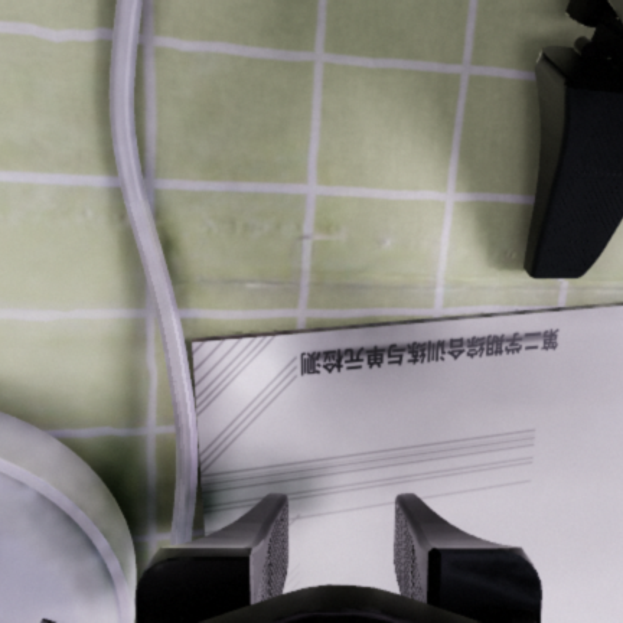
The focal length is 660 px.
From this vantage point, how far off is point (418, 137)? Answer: Roughly 209 mm
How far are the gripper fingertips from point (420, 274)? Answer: Roughly 86 mm
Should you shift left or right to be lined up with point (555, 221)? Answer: Right
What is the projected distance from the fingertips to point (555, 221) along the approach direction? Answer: Roughly 12 mm
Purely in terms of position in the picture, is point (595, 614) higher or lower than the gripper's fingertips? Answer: Lower
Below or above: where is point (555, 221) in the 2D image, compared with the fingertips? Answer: Above
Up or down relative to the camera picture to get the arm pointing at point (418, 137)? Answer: Up
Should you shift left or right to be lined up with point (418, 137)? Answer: Right
